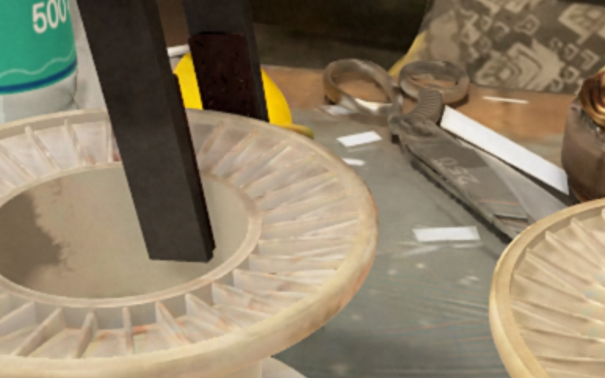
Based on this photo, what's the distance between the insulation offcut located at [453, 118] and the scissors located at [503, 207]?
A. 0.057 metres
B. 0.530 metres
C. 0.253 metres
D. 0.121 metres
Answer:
D
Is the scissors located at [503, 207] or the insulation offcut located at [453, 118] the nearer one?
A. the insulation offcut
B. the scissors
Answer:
B
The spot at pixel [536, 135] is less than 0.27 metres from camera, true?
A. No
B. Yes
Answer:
A
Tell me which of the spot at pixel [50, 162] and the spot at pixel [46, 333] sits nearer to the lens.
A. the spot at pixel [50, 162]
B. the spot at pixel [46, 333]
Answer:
B
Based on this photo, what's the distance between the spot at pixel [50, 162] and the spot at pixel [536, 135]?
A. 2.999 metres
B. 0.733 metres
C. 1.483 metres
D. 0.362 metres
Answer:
D
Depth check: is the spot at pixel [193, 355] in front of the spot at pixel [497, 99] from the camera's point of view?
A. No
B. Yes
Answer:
B
